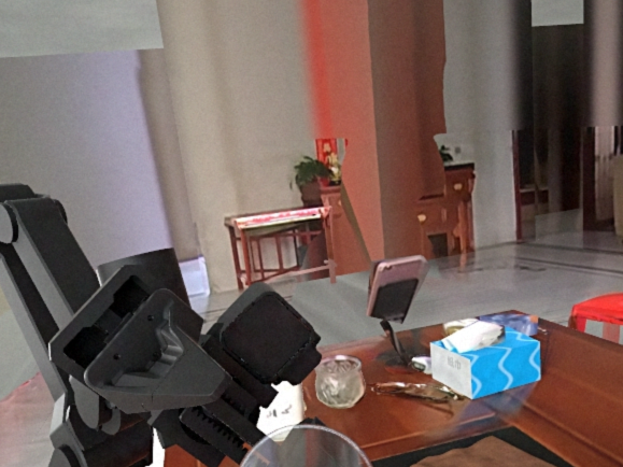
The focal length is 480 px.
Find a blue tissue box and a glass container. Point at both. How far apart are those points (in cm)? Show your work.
Blue tissue box: at (503, 351), depth ~ 70.9 cm
Glass container: at (335, 381), depth ~ 70.9 cm
Offset in the image plane ~ 25.1 cm
Depth offset = 70.9 - 70.9 = 0.0 cm
Total distance = sqrt(offset in the image plane**2 + depth offset**2) = sqrt(25.1**2 + 0.0**2) = 25.1 cm
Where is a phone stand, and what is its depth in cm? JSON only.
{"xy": [408, 277], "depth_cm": 86.0}
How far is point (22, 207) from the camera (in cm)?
42.4
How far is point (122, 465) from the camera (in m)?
0.448
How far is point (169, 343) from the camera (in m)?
0.235
